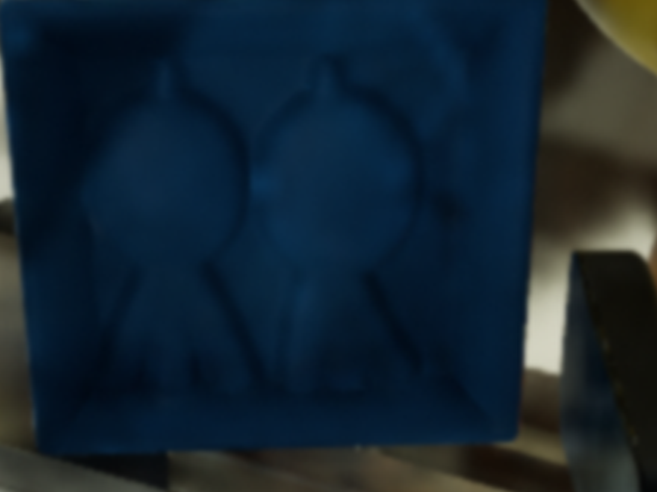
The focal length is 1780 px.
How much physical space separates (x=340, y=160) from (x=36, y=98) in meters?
0.031

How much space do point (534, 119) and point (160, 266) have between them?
0.138ft

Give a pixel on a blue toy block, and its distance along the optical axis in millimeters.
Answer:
(231, 78), 179 millimeters

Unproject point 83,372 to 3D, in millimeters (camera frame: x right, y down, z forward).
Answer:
(-27, 14, 194)

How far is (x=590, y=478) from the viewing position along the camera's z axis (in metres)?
0.163

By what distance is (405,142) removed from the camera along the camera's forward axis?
0.183 metres

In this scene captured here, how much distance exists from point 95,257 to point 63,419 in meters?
0.019

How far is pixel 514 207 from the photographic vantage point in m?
0.185

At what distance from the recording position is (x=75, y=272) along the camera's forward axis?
0.187 metres

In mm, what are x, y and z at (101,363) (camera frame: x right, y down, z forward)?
(-25, 13, 193)

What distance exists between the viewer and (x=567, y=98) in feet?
0.779

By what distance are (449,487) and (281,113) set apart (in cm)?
7.8

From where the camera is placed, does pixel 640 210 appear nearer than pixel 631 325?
No

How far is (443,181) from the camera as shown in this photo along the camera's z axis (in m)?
0.187

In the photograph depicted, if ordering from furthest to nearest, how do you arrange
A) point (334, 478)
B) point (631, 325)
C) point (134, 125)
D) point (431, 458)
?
point (431, 458)
point (334, 478)
point (134, 125)
point (631, 325)

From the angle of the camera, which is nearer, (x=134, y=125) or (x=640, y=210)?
(x=134, y=125)

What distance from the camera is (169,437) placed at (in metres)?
0.196

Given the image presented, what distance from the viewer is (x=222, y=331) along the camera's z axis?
192mm
